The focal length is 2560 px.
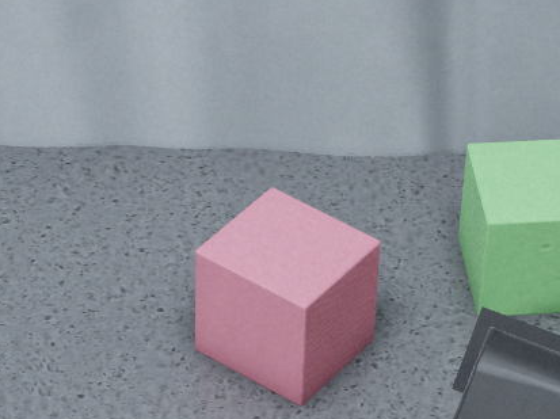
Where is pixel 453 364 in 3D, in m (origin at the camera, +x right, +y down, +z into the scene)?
(0.072, 0.064, 1.057)

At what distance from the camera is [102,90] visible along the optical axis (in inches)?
44.92

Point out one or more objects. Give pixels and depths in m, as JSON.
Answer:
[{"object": "green block", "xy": [511, 198], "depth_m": 1.058}, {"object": "red block", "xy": [322, 288], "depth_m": 1.008}]

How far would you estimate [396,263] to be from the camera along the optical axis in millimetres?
1104

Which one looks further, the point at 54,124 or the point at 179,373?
the point at 54,124

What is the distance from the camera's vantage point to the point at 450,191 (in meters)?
1.143

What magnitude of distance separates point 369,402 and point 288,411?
3.4 centimetres

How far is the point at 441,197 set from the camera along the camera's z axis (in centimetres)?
113.9

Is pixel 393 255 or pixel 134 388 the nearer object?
pixel 134 388

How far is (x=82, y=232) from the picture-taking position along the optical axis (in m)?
1.115

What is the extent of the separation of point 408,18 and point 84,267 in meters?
0.177

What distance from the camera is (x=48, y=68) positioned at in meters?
1.131

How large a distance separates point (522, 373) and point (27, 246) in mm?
505

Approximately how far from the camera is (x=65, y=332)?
106.5cm

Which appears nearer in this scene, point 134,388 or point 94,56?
point 134,388

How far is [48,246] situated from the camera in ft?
3.632

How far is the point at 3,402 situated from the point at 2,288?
0.069 metres

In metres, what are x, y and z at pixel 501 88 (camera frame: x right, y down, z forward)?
(0.098, -0.054, 1.138)
